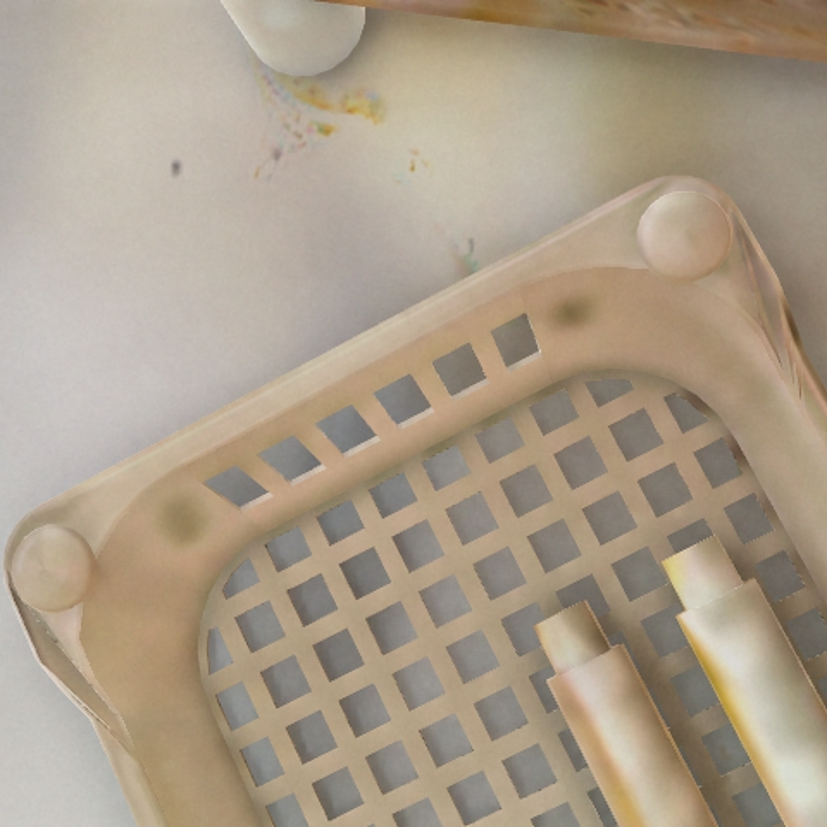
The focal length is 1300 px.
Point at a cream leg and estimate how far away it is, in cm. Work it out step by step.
Position in the image: (646, 789)
Edges: (581, 748), (658, 709)
Size in the image = sqrt((658 - 581)**2 + (748 - 709)**2) = 86 px
Actual size ~ 1.9 cm
Depth = focal length * actual size / size in the image = 1300 * 1.9 / 86 = 28.7 cm
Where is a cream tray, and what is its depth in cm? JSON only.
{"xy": [107, 596], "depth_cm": 28.8}
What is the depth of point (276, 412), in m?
0.278
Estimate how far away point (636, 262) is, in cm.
26.9
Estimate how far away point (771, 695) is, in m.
0.273
